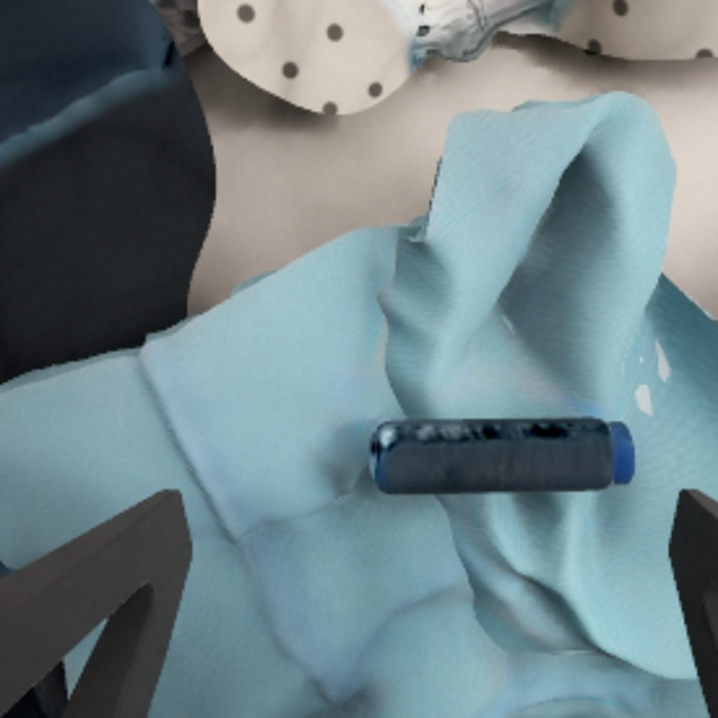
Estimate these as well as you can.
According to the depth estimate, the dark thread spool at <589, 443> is 6 inches from the camera.
